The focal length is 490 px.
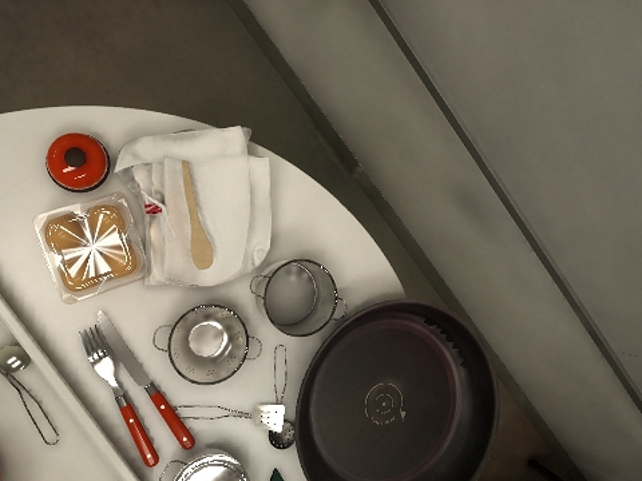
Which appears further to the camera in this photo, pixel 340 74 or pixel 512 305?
pixel 512 305

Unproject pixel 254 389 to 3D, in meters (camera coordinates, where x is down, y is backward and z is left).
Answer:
(0.200, -0.653, 0.089)

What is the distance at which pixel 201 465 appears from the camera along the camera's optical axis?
1.923 feet

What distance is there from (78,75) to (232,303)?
3.060 ft

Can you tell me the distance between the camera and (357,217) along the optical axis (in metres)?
1.514

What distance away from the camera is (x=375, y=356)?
712mm

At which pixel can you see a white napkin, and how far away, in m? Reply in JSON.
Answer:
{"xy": [151, 165], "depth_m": 0.592}

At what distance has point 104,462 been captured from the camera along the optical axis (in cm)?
57.9

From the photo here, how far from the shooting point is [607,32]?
0.662 metres

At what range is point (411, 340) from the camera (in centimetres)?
73.4

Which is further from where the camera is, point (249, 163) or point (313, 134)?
point (313, 134)

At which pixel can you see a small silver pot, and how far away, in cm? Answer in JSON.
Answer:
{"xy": [310, 287], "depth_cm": 68.3}

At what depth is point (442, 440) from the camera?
750 mm

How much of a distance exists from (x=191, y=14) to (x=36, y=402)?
1139mm

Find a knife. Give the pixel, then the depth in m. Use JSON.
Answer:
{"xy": [169, 410], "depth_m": 0.603}

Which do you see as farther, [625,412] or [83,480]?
[625,412]

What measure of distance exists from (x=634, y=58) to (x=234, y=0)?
1030 millimetres

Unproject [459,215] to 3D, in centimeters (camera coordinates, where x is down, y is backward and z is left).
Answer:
(-6.1, -122.3, -33.7)

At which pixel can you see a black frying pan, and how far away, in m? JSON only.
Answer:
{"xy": [412, 382], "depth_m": 0.733}

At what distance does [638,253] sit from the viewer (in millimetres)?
872

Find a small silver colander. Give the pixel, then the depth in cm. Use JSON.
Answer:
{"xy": [213, 330], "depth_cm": 62.8}

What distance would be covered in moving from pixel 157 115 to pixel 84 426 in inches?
15.15
